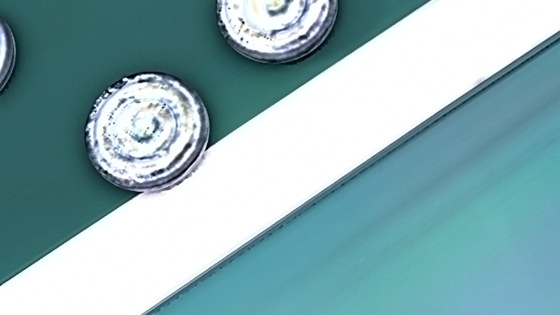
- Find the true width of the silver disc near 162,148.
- 2 inches
